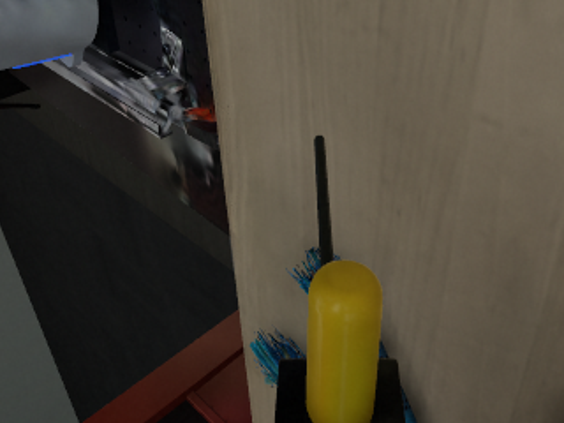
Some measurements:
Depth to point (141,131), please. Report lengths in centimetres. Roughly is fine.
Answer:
74 cm
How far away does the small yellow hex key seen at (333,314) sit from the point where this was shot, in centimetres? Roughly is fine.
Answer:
10 cm
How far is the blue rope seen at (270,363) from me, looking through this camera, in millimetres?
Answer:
388 mm
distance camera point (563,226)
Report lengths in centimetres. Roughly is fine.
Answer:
21 cm
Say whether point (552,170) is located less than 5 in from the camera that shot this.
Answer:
no
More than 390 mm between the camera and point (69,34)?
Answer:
yes
